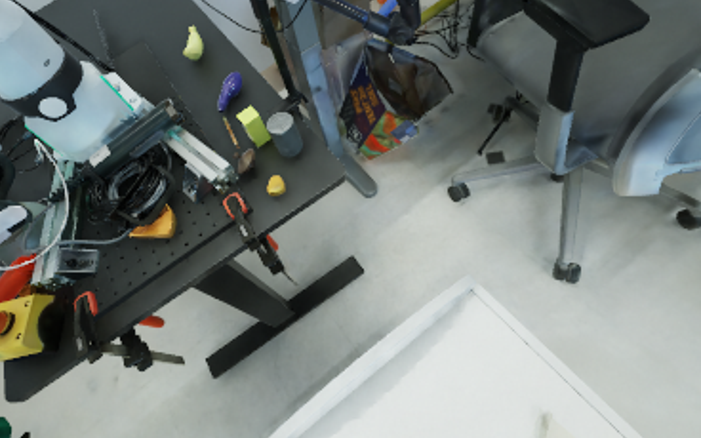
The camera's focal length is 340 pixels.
> Need depth of the yellow emergency button box at 14,326 from the camera. (Unit: mm)
417
> Need depth of the coiled black cable at 103,197 from the camera. (Unit: mm)
521
> Need depth of the white panel at 404,330 from the camera. (Unit: mm)
274
> Need depth of the spot at pixel 520,181 from the camera. (Unit: mm)
1279
> Need depth of the spot at pixel 124,179 from the camera. (Unit: mm)
553
> Need depth of the spot at pixel 602,419 from the camera. (Unit: mm)
282
> Please tell me the depth of the spot at pixel 338,67 as seen from the camera. (Unit: mm)
1167
